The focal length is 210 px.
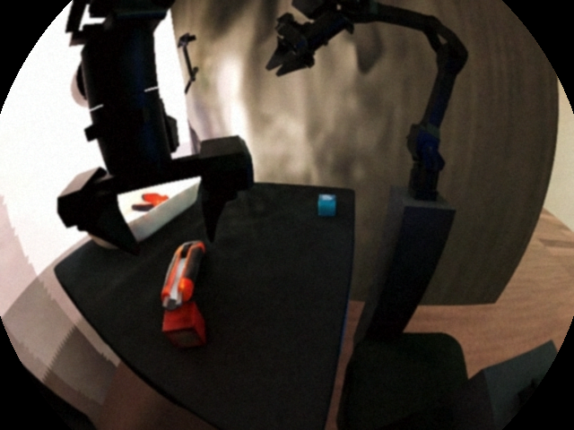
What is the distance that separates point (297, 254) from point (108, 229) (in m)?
0.225

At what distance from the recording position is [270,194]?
1.584 feet

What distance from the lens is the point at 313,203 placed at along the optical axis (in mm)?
426

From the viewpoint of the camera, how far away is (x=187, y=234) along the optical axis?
332 mm

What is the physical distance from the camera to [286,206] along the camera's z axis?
419 millimetres

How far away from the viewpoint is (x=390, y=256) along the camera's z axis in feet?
1.596

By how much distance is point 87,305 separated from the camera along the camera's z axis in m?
0.168

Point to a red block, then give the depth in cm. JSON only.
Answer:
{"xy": [186, 322], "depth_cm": 14.4}

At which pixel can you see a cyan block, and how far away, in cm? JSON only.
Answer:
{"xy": [329, 202], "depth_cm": 36.1}

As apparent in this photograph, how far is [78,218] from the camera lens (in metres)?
0.113

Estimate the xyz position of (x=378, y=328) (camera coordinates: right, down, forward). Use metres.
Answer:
(0.314, 0.388, 0.597)

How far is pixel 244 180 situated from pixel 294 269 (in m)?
0.142

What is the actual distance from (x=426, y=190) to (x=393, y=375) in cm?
58.1

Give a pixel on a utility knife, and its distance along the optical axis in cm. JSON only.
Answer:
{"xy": [183, 272], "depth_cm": 18.8}

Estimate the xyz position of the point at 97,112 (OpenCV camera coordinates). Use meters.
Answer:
(-0.122, -0.066, 0.084)

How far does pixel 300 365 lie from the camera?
0.456 feet

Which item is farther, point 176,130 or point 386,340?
point 386,340

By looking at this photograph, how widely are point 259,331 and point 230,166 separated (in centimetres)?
14.6

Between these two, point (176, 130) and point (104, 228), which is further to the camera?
point (176, 130)

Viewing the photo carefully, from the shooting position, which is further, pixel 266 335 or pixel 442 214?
pixel 442 214
